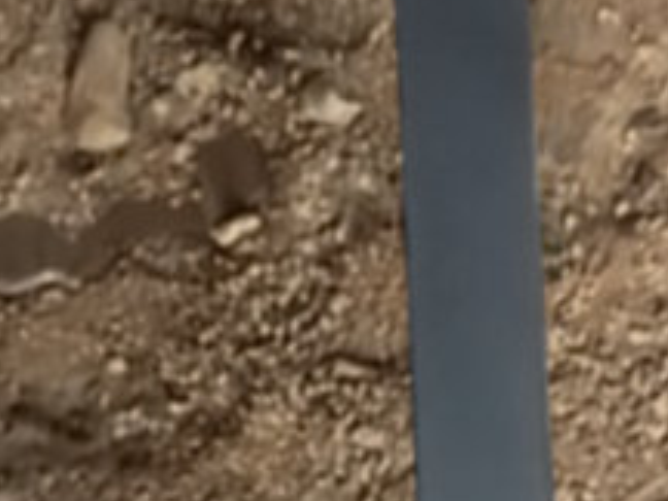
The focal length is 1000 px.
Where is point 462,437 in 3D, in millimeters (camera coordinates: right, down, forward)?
(30, 43, 228)

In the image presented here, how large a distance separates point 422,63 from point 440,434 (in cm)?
8.6

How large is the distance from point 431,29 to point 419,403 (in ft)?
0.284

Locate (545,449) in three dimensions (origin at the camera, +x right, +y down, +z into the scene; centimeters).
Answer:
(4.9, 4.6, 22.6)

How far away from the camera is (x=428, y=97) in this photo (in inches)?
9.09

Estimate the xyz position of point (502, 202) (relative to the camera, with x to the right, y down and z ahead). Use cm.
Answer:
(3.9, -1.1, 22.9)

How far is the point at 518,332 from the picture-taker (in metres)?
0.228

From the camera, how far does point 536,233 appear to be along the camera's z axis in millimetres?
228

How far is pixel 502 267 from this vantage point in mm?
228

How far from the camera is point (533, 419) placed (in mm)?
227

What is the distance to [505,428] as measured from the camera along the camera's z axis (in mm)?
227

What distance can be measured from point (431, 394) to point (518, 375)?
20mm

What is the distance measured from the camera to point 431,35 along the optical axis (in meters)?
0.231

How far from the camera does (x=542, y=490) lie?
8.90 inches

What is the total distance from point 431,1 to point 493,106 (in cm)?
2.9

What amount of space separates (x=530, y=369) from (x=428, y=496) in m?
0.037

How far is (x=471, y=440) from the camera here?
0.747 feet

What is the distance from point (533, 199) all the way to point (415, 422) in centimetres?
5.8
